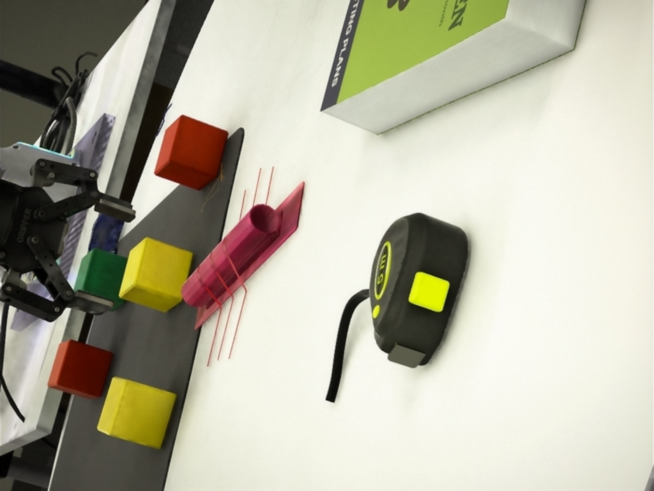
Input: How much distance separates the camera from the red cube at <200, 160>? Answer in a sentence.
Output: Seen from the camera, the red cube at <200, 160> lies at a depth of 137 centimeters.
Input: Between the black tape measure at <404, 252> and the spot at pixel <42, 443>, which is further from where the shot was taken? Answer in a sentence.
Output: Of the spot at pixel <42, 443> and the black tape measure at <404, 252>, the more distant from the viewpoint is the spot at pixel <42, 443>.
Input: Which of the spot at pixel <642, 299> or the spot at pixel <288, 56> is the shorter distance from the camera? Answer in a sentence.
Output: In the comparison between the spot at pixel <642, 299> and the spot at pixel <288, 56>, the closer to the camera is the spot at pixel <642, 299>.
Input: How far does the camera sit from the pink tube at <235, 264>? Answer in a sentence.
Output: The depth of the pink tube at <235, 264> is 119 centimeters.
